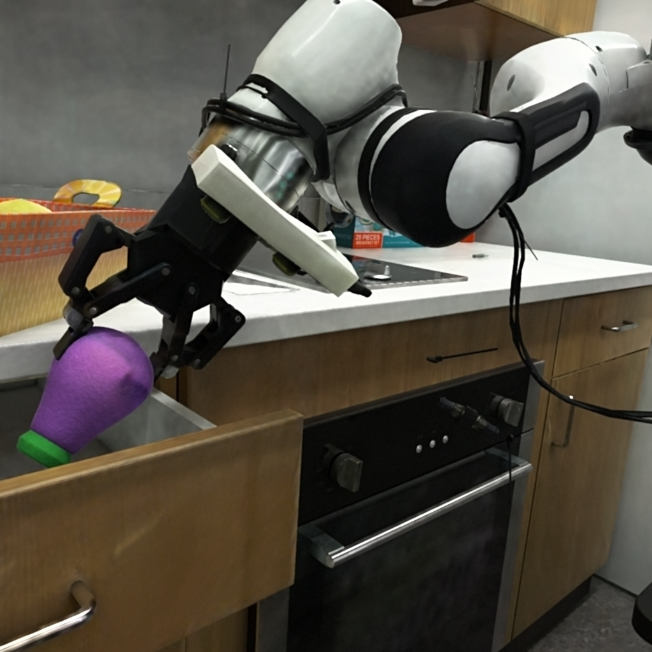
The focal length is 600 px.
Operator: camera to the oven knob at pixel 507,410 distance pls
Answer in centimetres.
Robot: 96.4 centimeters
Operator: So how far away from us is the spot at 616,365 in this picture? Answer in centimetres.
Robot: 131.7 centimeters
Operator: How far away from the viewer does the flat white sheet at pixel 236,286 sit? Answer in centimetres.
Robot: 77.5 centimeters
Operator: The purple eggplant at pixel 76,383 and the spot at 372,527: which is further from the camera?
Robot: The spot at 372,527
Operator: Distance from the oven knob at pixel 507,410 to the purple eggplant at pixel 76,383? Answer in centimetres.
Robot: 72.2 centimeters
